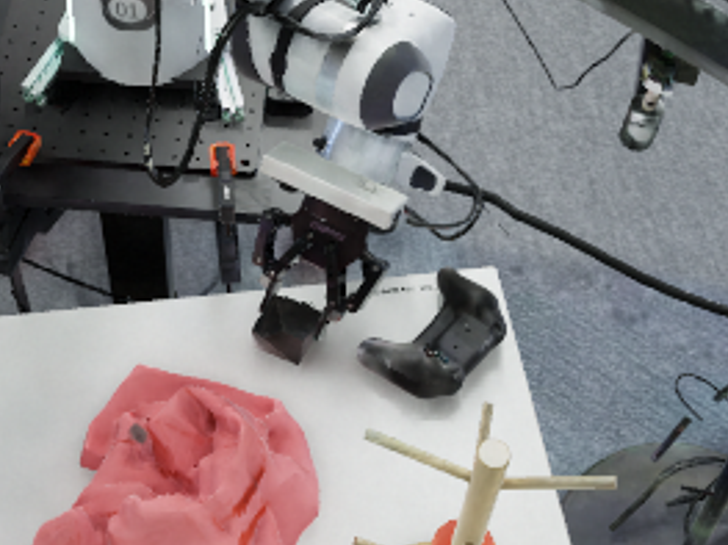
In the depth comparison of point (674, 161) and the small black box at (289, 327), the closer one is the small black box at (289, 327).
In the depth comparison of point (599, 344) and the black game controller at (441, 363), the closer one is the black game controller at (441, 363).
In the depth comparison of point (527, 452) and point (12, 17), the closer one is point (527, 452).
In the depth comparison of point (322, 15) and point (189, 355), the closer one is point (322, 15).
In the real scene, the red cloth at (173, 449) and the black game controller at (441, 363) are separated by 0.3m, point to point.
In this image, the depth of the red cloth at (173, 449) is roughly 1.1m.
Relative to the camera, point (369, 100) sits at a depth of 1.1m.
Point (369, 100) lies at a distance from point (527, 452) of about 0.4m.
